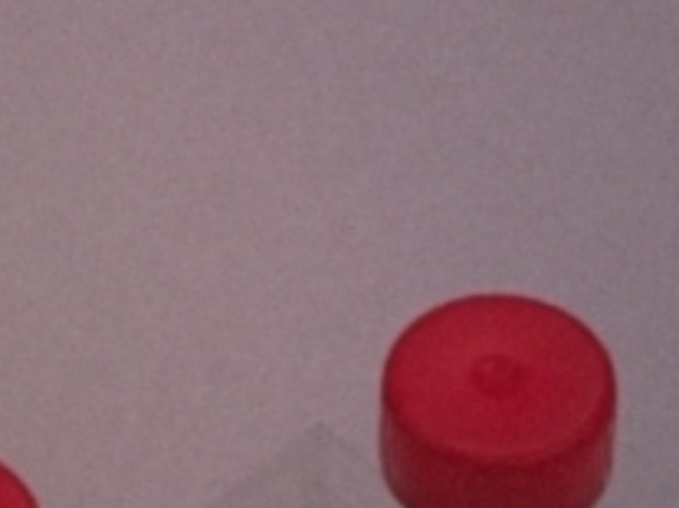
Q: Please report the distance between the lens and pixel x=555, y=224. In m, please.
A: around 0.724 m
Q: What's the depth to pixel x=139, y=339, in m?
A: around 0.714 m
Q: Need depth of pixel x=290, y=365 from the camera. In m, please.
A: around 0.711 m
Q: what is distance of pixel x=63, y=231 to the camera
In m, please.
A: around 0.725 m
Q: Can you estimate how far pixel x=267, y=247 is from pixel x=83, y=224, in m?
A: around 0.022 m
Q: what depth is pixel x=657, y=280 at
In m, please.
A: around 0.718 m
